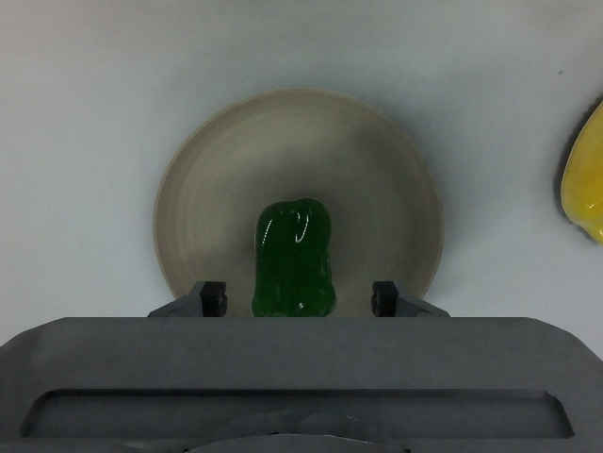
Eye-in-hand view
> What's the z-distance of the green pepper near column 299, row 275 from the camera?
24.4 centimeters.
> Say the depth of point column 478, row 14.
24.6 centimeters.
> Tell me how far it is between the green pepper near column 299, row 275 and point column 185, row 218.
11.1 centimeters.
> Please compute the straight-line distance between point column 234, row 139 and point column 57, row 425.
21.1 centimeters.
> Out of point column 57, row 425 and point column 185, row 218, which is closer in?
Point column 57, row 425.
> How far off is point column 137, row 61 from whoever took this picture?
25.6 centimeters.
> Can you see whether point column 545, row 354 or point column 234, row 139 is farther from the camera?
Point column 234, row 139.
